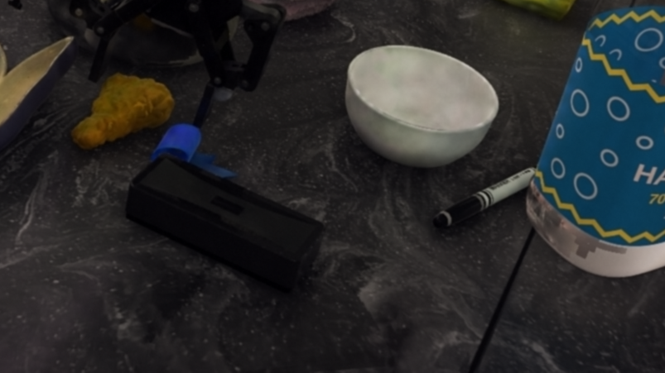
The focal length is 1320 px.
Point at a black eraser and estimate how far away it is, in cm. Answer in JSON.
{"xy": [182, 191], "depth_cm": 84.7}
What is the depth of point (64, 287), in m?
0.789
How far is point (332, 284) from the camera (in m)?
0.840
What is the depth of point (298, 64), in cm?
107.0
